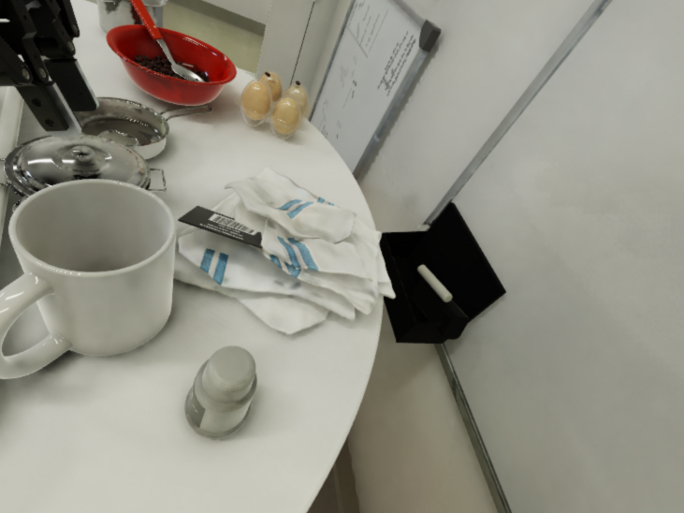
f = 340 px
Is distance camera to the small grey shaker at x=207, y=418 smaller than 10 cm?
no

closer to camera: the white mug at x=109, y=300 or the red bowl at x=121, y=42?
the white mug

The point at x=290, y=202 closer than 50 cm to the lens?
yes

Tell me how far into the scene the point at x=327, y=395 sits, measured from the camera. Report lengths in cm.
28.4 cm

